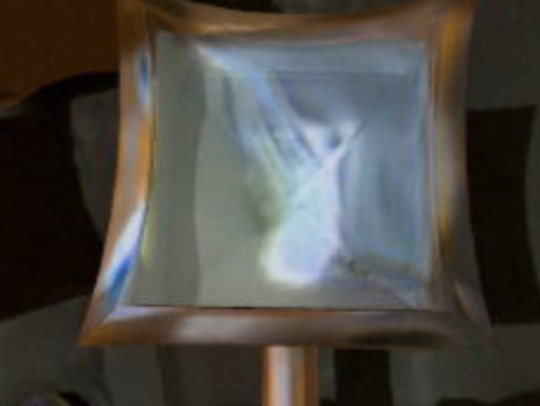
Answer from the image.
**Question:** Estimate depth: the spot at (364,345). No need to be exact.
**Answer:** 0.15 meters

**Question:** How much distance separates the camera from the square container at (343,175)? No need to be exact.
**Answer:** 0.19 meters

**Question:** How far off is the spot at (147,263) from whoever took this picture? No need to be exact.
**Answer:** 0.16 meters

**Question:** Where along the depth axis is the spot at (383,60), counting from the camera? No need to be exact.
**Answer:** 0.18 meters

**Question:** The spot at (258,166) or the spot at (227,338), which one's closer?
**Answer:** the spot at (227,338)

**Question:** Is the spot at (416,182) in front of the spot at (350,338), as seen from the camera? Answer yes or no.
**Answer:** no

